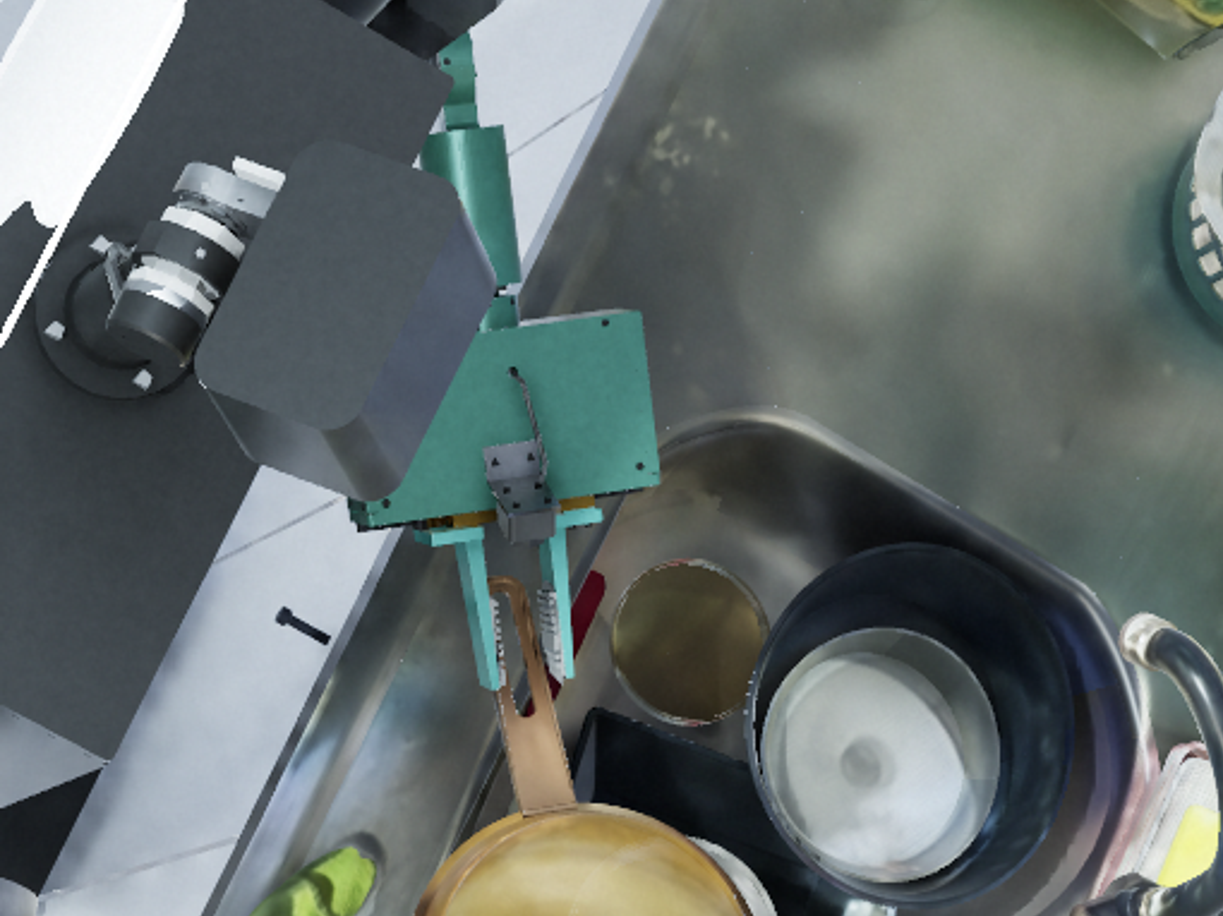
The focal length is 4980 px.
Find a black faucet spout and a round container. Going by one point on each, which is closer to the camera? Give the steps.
Black faucet spout: pixel (1161, 648), depth ≈ 234.3 cm
Round container: pixel (874, 703), depth ≈ 275.2 cm
Compare the depths: 234.3 < 275.2
Closer to the camera: black faucet spout
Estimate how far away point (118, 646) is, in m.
1.963
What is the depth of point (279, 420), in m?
1.815
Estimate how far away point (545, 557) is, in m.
2.477
